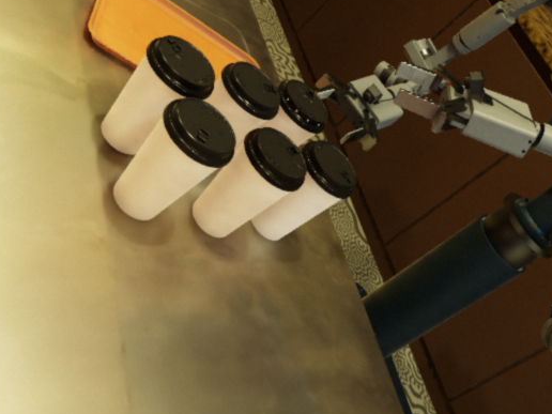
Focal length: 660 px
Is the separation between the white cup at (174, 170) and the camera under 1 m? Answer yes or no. Yes
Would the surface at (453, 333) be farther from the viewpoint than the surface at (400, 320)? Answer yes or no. Yes
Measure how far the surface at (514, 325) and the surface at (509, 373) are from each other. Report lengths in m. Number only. 0.16
